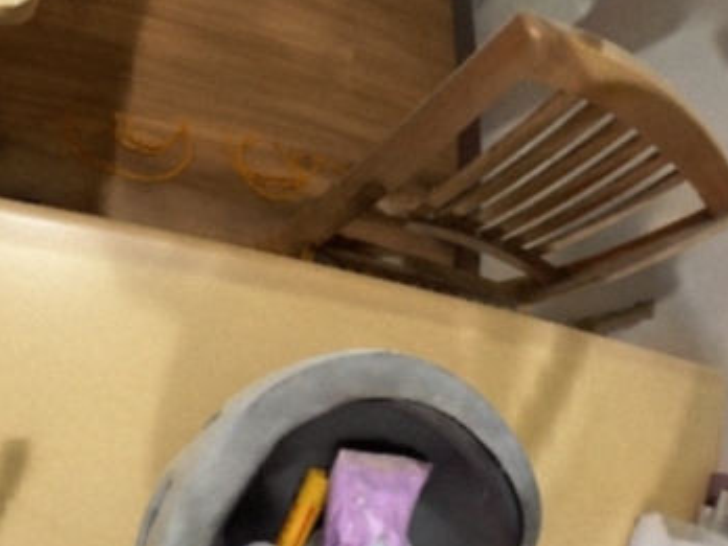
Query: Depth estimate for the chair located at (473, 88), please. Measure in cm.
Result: 43.5 cm.
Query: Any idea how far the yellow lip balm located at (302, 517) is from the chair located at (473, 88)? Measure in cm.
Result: 35.7 cm.
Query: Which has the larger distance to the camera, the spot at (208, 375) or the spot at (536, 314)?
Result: The spot at (536, 314).
